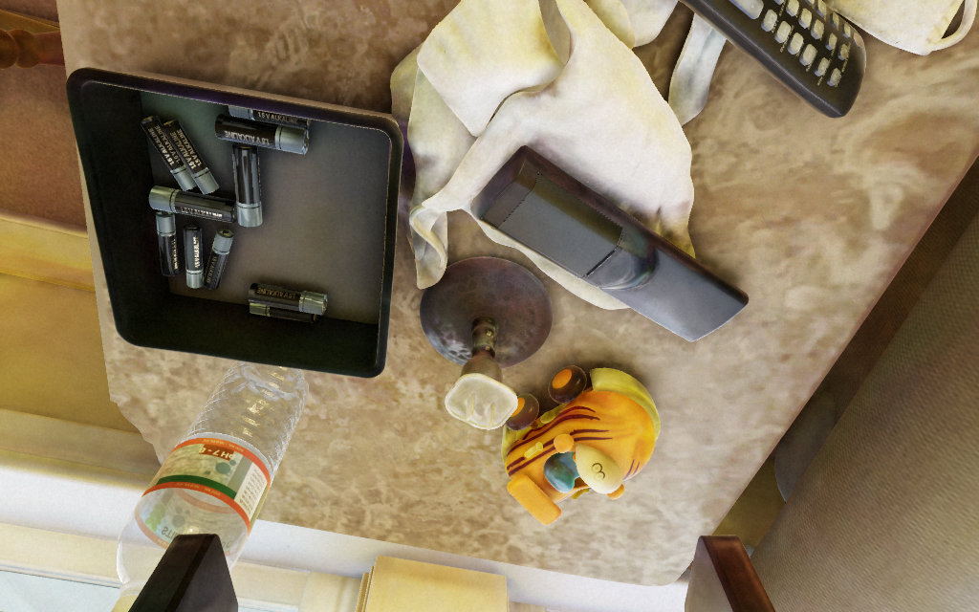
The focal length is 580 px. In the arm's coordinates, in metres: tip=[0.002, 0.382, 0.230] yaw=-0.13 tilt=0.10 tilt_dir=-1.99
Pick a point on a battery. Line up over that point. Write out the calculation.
Battery: pixel (205, 185)
Spot straight below the gripper: (490, 169)
Gap right in the image ≈ -0.173 m
Gap up in the image ≈ -0.024 m
Image right, in the arm's axes = (cos(yaw), sin(yaw)) = (cos(-0.13), sin(-0.13)) = (0.992, -0.130)
Image up, in the arm's axes = (-sin(yaw), cos(yaw)) = (0.130, 0.992)
Move = gap right × image right + gap up × image up = -0.173 × (0.992, -0.130) + (-0.024) × (0.130, 0.992) = (-0.175, -0.001) m
New position = tip + move = (0.002, 0.382) + (-0.175, -0.001) = (-0.173, 0.381) m
Length of the move = √((-0.175)² + (-0.001)²) = 0.175 m
Lined up already (within 0.02 m)? 0.175 ≥ 0.02, so no
